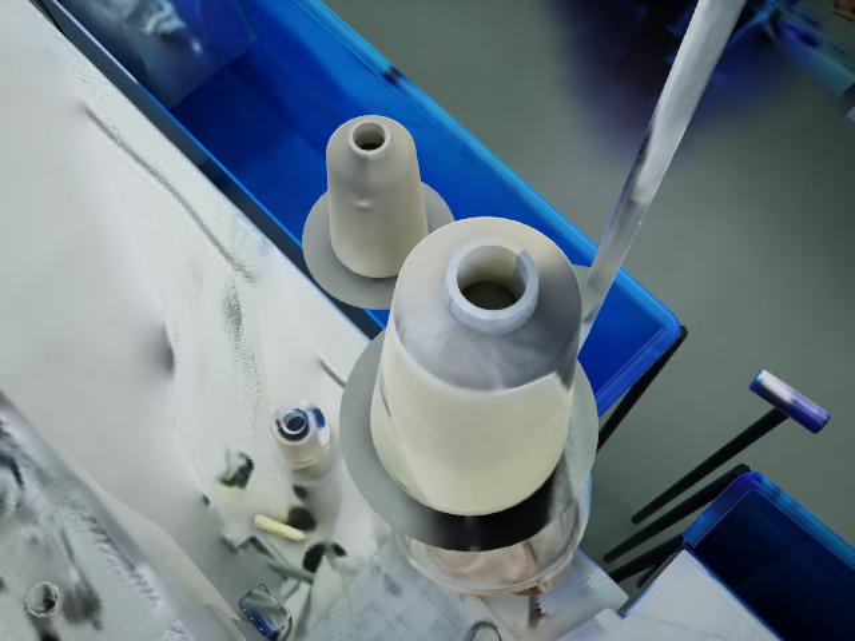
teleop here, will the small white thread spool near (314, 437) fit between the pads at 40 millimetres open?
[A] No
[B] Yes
[A]
